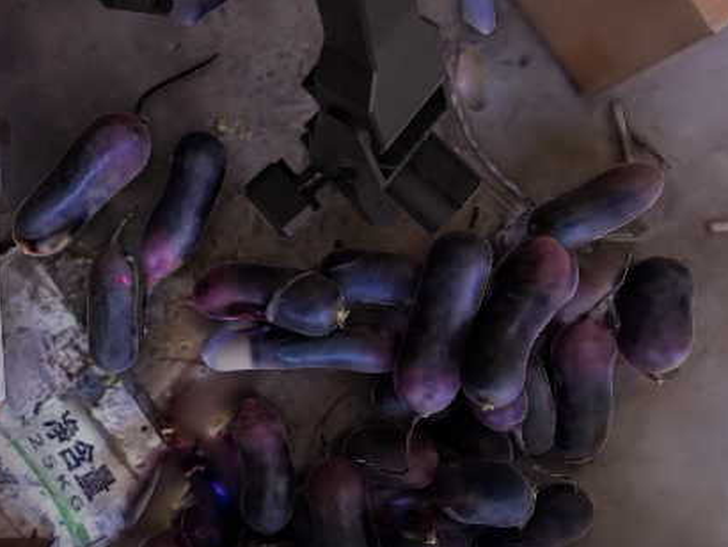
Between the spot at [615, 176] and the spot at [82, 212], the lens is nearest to the spot at [82, 212].
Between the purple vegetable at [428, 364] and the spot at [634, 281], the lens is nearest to the purple vegetable at [428, 364].
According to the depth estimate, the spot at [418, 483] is 60 centimetres from the camera.
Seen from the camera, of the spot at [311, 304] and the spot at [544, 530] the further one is the spot at [544, 530].
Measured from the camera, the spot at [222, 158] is 59 centimetres away.
